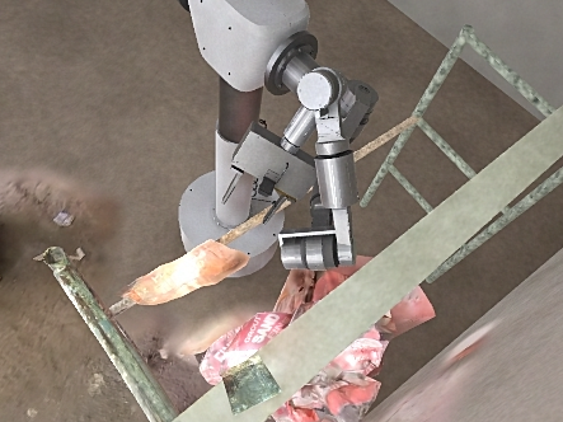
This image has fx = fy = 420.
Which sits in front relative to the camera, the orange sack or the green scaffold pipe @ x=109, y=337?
green scaffold pipe
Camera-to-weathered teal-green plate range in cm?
83.2
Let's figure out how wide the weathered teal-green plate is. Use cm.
9.3
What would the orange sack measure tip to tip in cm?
35.2
